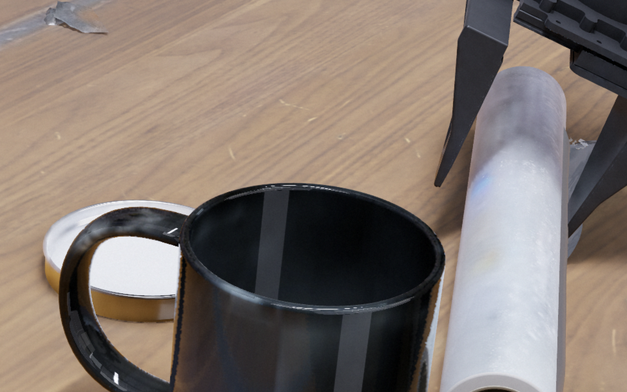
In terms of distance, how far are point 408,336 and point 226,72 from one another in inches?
17.09

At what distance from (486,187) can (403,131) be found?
0.491 ft

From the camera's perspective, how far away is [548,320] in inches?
28.30

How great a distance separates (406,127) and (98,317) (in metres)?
0.261

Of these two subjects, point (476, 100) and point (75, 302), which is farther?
point (476, 100)

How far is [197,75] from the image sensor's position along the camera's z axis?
3.291 feet

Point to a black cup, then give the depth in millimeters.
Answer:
[351,280], 670 millimeters

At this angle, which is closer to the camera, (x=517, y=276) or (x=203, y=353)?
(x=203, y=353)

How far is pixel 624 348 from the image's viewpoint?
781mm

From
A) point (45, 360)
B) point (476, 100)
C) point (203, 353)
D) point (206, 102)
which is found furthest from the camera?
point (206, 102)

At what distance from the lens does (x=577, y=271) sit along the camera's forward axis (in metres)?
0.839

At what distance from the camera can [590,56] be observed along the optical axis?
0.789 m

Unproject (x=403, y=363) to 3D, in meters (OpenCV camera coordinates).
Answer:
(0.030, 0.056, 0.604)

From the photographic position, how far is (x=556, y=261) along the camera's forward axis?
77.1cm

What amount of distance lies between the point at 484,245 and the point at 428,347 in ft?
0.502

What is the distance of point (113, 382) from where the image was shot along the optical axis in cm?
67.3

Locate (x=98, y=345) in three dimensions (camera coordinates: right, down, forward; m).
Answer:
(-0.081, 0.056, 0.677)

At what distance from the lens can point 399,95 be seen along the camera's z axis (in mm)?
1003
